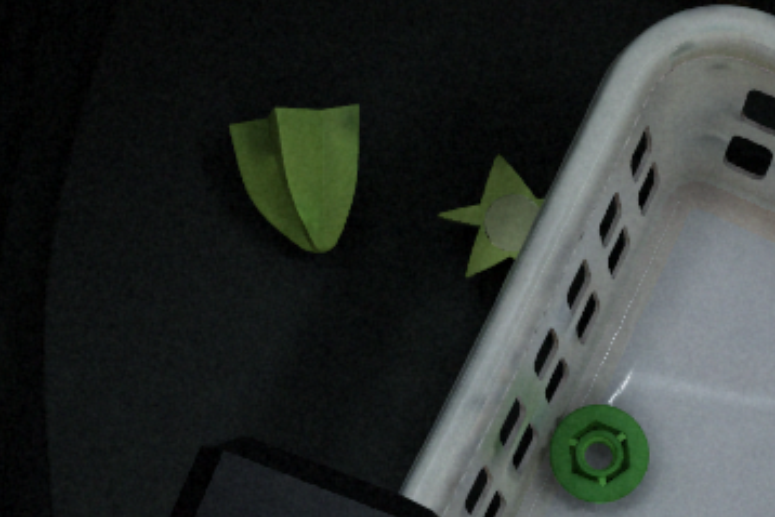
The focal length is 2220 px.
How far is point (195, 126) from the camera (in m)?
0.827
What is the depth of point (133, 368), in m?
0.804
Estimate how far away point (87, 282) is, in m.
0.812
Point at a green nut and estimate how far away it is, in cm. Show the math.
Pixel: (568, 472)
Endpoints: (550, 454), (649, 454)
Span in the image = 649 - 550 = 99 px
True span: about 3.4 cm
Distance = focal length * true span / span in the image = 2220 * 3.4 / 99 = 76.2 cm
